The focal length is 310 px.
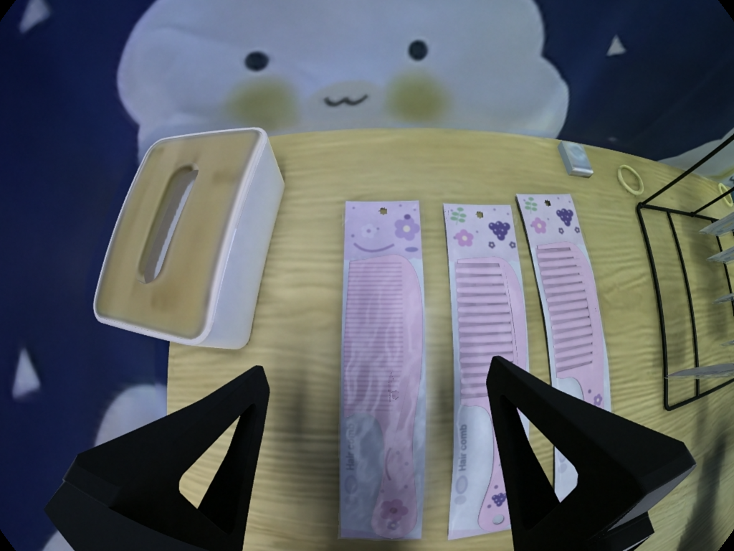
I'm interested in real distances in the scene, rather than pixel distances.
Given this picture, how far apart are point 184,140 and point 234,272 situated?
13.0cm

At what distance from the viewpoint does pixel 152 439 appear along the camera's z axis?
0.051 m

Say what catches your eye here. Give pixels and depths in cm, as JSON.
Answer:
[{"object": "small silver block", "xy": [573, 151], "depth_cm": 23.8}, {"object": "black wire rack", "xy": [649, 252], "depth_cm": 21.0}, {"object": "pink comb", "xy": [573, 323], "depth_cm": 19.7}, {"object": "white tissue box", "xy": [255, 217], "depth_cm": 20.1}]

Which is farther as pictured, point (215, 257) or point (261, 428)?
point (215, 257)

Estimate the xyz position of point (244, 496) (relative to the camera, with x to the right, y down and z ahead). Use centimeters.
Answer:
(-4.1, 7.4, 7.9)

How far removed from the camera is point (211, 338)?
16.1 centimetres

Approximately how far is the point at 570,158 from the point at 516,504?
0.289 m

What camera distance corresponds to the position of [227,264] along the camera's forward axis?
6.65 inches

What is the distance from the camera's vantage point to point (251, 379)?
9.6cm

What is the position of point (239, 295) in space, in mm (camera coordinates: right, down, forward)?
(-84, 13, 190)

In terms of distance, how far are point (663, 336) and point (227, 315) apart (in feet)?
1.187

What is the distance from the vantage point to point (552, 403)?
6.2 cm

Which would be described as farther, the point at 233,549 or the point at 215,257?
the point at 215,257

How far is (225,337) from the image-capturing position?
0.582ft

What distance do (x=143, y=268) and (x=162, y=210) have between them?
0.046 meters

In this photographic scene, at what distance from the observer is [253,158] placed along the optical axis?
0.627 feet

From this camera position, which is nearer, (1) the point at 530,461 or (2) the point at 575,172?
(1) the point at 530,461

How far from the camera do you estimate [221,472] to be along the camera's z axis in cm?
8.1
